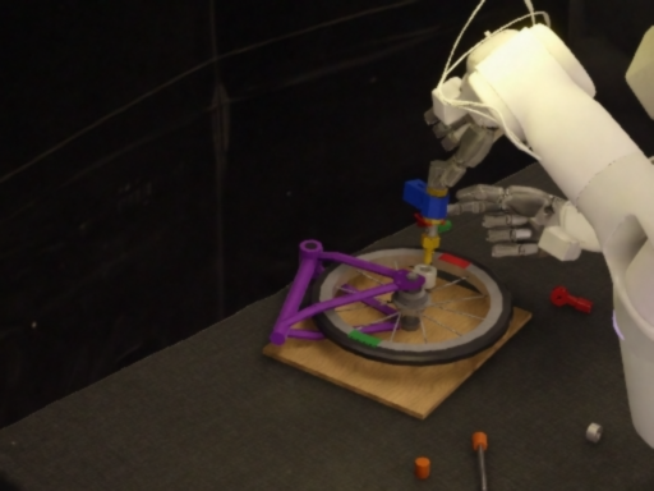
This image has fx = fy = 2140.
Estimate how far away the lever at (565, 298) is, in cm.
300.6
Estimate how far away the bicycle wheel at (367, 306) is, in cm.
292.5
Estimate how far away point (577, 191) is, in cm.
227.0
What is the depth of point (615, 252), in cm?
227.9
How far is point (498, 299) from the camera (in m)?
2.897
